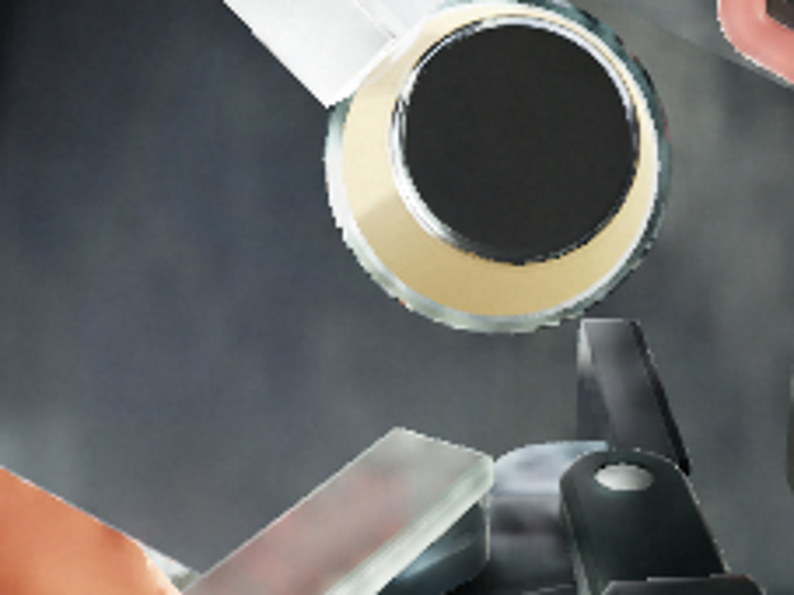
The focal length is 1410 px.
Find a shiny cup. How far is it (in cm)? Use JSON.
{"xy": [435, 166], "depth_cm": 26.3}
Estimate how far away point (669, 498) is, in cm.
12.1
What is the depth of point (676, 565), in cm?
11.1
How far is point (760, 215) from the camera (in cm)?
25.7
